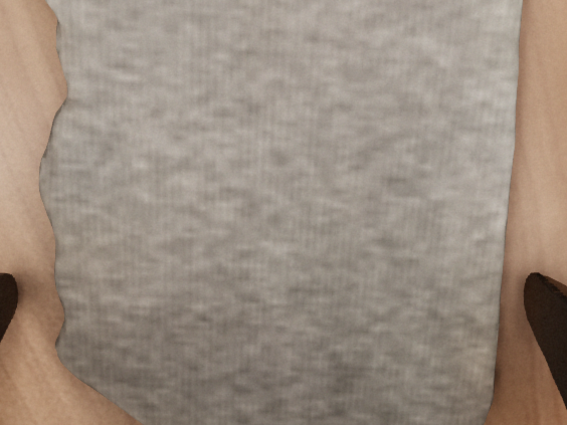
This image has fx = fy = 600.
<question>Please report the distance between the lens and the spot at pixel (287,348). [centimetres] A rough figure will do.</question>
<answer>Approx. 10 cm.</answer>
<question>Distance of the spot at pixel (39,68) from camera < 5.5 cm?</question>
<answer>Nope.</answer>
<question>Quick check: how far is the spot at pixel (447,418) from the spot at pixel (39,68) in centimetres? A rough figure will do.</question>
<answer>Approx. 9 cm.</answer>
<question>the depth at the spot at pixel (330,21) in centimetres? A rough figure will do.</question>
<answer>Approx. 9 cm.</answer>
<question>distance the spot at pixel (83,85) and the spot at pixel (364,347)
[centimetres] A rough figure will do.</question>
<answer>Approx. 6 cm.</answer>
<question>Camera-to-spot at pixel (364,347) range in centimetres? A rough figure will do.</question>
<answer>Approx. 10 cm.</answer>
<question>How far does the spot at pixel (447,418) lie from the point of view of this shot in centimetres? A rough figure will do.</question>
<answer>Approx. 11 cm.</answer>
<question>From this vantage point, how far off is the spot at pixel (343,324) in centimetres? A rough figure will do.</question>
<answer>Approx. 10 cm.</answer>
